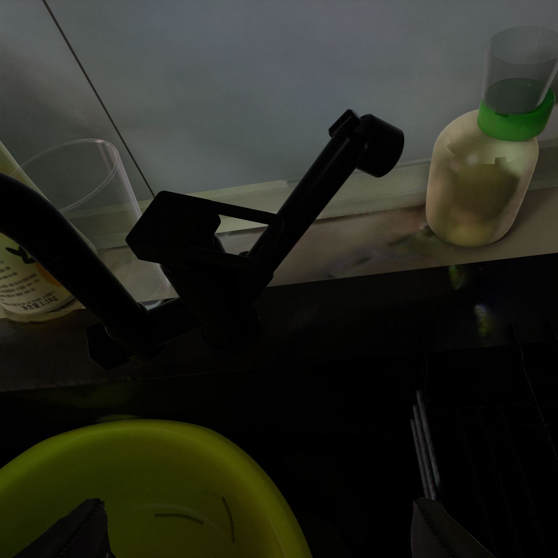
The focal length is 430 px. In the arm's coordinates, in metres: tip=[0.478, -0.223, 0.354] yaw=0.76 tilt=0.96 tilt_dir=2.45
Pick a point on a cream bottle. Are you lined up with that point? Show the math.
Cream bottle: at (487, 195)
Going straight down, the gripper lands: below the picture
Error right in the picture ≈ 0.128 m
Error up in the picture ≈ 0.208 m
Picture right, in the arm's axes = (cos(yaw), sin(yaw)) = (cos(0.76), sin(0.76)) = (0.725, 0.689)
Picture up, in the arm's axes = (-sin(yaw), cos(yaw)) = (-0.689, 0.725)
Move = error right × picture right + error up × picture up = 0.128 × (0.725, 0.689) + 0.208 × (-0.689, 0.725) = (-0.051, 0.239) m
New position = tip + move = (0.478, -0.223) + (-0.051, 0.239) = (0.427, 0.016) m
Length of the move = √((-0.051)² + 0.239²) = 0.244 m
Lined up (within 0.02 m)? 0.244 ≥ 0.02, so no
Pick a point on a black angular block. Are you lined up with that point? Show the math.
Black angular block: at (183, 217)
Going straight down, the gripper lands: below the picture
Error right in the picture ≈ -0.062 m
Error up in the picture ≈ 0.160 m
Picture right, in the arm's axes = (cos(yaw), sin(yaw)) = (cos(0.76), sin(0.76)) = (0.725, 0.689)
Picture up, in the arm's axes = (-sin(yaw), cos(yaw)) = (-0.689, 0.725)
Move = error right × picture right + error up × picture up = -0.062 × (0.725, 0.689) + 0.160 × (-0.689, 0.725) = (-0.155, 0.073) m
New position = tip + move = (0.478, -0.223) + (-0.155, 0.073) = (0.323, -0.150) m
Length of the move = √((-0.155)² + 0.073²) = 0.171 m
Lined up (within 0.02 m)? 0.171 ≥ 0.02, so no
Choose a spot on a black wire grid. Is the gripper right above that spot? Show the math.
Black wire grid: at (422, 400)
Going straight down, the gripper lands: below the picture
Error right in the picture ≈ 0.070 m
Error up in the picture ≈ 0.095 m
Picture right, in the arm's axes = (cos(yaw), sin(yaw)) = (cos(0.76), sin(0.76)) = (0.725, 0.689)
Picture up, in the arm's axes = (-sin(yaw), cos(yaw)) = (-0.689, 0.725)
Move = error right × picture right + error up × picture up = 0.070 × (0.725, 0.689) + 0.095 × (-0.689, 0.725) = (-0.015, 0.117) m
New position = tip + move = (0.478, -0.223) + (-0.015, 0.117) = (0.463, -0.106) m
Length of the move = √((-0.015)² + 0.117²) = 0.118 m
Lined up (within 0.02 m)? 0.118 ≥ 0.02, so no
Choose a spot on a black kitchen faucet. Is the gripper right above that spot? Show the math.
Black kitchen faucet: at (237, 323)
Going straight down, the gripper lands: below the picture
Error right in the picture ≈ -0.055 m
Error up in the picture ≈ 0.144 m
Picture right, in the arm's axes = (cos(yaw), sin(yaw)) = (cos(0.76), sin(0.76)) = (0.725, 0.689)
Picture up, in the arm's axes = (-sin(yaw), cos(yaw)) = (-0.689, 0.725)
Move = error right × picture right + error up × picture up = -0.055 × (0.725, 0.689) + 0.144 × (-0.689, 0.725) = (-0.139, 0.067) m
New position = tip + move = (0.478, -0.223) + (-0.139, 0.067) = (0.339, -0.156) m
Length of the move = √((-0.139)² + 0.067²) = 0.154 m
Lined up (within 0.02 m)? 0.154 ≥ 0.02, so no
